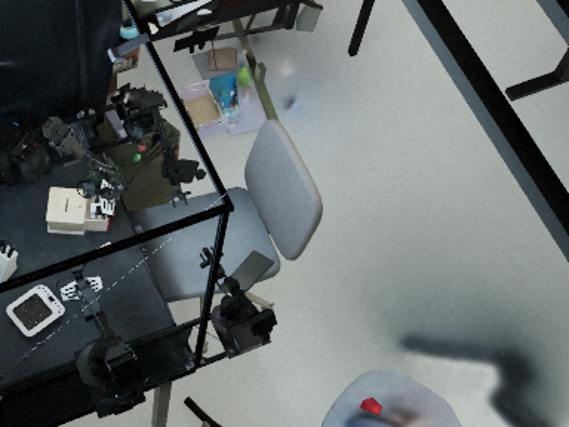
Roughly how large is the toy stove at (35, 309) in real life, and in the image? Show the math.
Physical span ≈ 18.2 cm
Edge pixels: (15, 324), (54, 296)
Span in the image = √((54 - 15)² + (324 - 296)²) = 48 px
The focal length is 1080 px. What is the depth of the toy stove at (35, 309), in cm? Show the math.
Distance from the camera = focal length · physical span / span in the image = 1080 · 18.2 / 48 = 409.5 cm
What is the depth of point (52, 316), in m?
4.077
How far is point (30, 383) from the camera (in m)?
3.967
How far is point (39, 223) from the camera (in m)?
4.295
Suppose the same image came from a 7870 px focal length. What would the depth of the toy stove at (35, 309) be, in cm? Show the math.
Distance from the camera = focal length · physical span / span in the image = 7870 · 18.2 / 48 = 2984.0 cm
